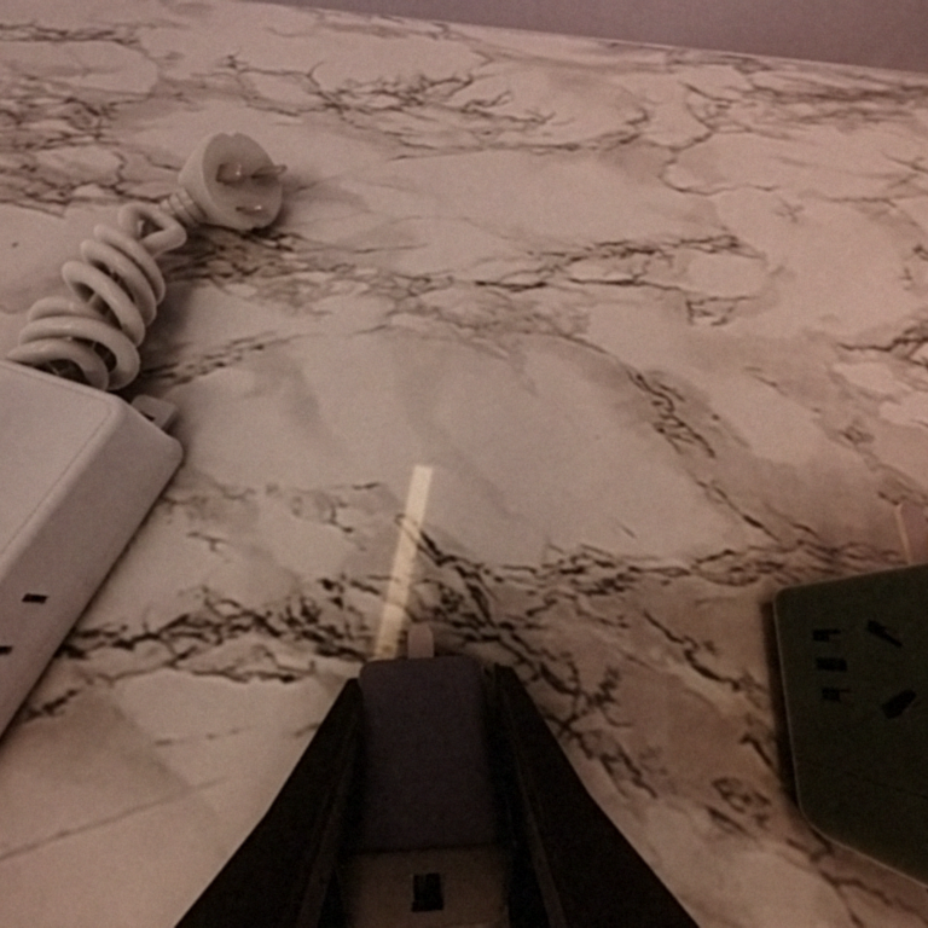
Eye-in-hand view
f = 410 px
**Question:** How far across, left or right, is the white power strip socket @ (40, 469) from the jaws? Use a full sentence.
**Answer:** To line the gripper up with the white power strip socket @ (40, 469), it needs to move 3.8 inches to the left.

**Question:** Tell me the distance from the viewpoint to the white power strip socket @ (40, 469). Use a full sentence.
**Answer:** The estimated depth of the white power strip socket @ (40, 469) from the camera is 4.2 inches.

**Question:** For the hand to aim right at the white power strip socket @ (40, 469), up or down according to its camera? Use a full sentence.
**Answer:** To line up on the white power strip socket @ (40, 469), the camera view shows the gripper should go up.

